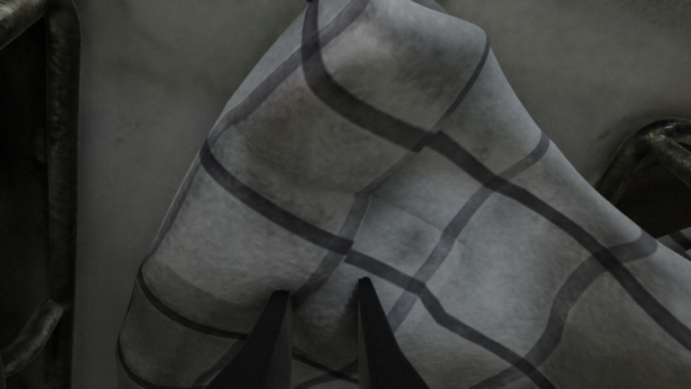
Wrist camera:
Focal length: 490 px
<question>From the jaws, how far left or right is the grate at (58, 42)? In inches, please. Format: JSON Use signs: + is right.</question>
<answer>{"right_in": -2.7}</answer>
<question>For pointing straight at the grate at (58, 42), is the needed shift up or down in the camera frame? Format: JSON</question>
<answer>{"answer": "up"}</answer>
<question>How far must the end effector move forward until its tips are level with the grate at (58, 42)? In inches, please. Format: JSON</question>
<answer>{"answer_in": 0.9}</answer>
